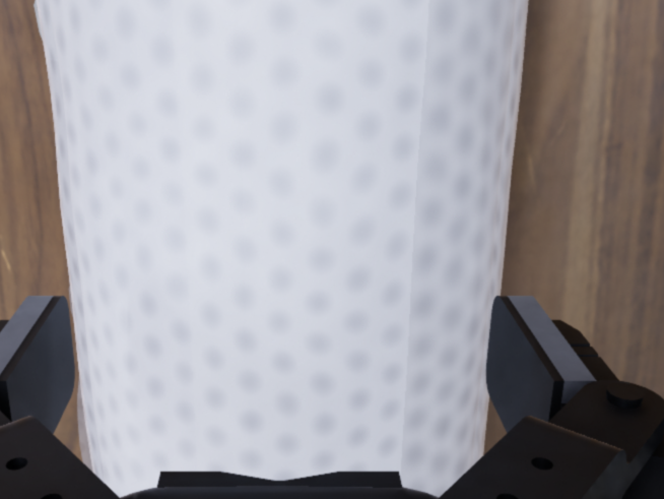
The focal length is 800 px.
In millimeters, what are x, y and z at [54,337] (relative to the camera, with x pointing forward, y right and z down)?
(147, -52, 17)

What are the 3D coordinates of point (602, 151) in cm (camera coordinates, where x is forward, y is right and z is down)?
(28.1, 9.2, -3.3)

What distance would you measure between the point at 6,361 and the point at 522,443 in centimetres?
8.1

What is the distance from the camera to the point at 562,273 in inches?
11.68

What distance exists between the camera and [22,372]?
0.129 metres

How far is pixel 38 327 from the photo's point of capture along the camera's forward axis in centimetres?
13.9

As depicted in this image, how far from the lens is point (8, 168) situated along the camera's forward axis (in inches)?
11.91

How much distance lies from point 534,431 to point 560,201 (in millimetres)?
198

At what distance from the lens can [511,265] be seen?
0.976ft

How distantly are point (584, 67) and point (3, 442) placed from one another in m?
0.232

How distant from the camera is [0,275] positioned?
1.045 feet

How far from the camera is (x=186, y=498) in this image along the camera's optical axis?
96 millimetres

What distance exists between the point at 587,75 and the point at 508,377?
15.5cm

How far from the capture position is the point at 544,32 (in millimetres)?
269

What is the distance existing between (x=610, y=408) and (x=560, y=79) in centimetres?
18.0

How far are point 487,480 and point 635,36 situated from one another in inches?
8.49

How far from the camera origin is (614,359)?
306mm

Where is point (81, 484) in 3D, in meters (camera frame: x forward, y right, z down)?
(0.088, -0.028, 0.026)
